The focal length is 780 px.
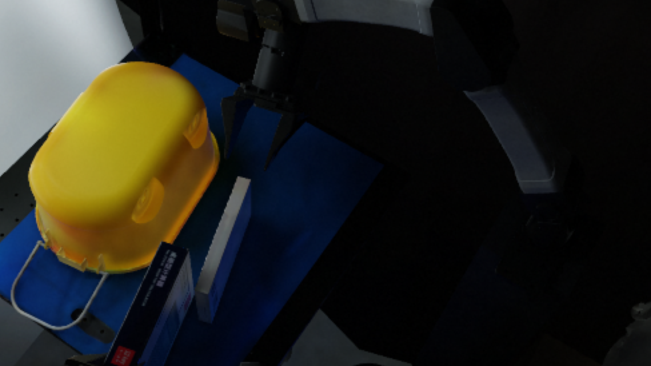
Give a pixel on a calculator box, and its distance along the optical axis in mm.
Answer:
(148, 306), 899 mm

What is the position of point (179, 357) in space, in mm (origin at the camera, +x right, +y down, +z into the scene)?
(-192, 229, 1010)

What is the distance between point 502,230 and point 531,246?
1.87 inches

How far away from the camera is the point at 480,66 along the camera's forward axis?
2.889 ft

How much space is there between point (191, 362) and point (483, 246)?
1.479ft

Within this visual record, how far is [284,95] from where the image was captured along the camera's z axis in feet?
3.36

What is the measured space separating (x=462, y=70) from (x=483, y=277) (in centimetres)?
41.8

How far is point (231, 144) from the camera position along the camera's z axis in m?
1.04

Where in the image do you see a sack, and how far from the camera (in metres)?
(639, 362), 1.306 metres

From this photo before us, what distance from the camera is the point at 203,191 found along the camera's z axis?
113.3cm

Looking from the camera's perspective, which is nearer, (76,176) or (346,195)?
(76,176)

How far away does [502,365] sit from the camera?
4.531 ft

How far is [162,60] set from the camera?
126.8 centimetres

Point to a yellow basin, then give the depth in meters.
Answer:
(132,172), 0.989 meters

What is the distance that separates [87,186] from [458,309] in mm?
666

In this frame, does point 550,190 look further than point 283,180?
No

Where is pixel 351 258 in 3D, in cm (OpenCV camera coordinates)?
(3.7, 10.8, 111.0)

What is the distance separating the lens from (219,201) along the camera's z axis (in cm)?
113.8

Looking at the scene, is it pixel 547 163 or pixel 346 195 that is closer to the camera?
pixel 547 163

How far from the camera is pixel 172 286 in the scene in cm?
91.7
